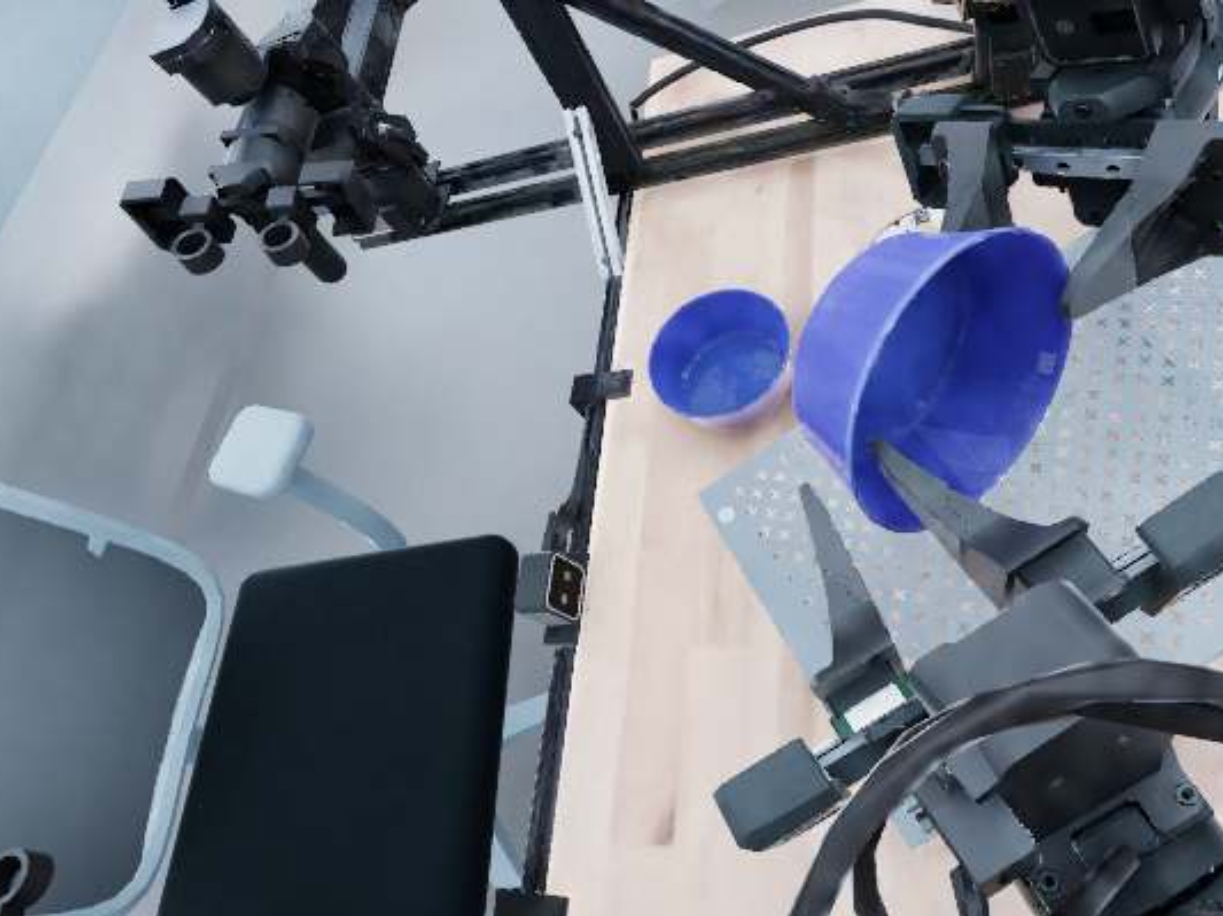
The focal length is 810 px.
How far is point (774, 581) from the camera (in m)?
0.440
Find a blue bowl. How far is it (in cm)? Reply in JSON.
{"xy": [735, 379], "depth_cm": 66.7}
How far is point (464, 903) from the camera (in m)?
0.923
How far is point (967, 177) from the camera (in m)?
0.345
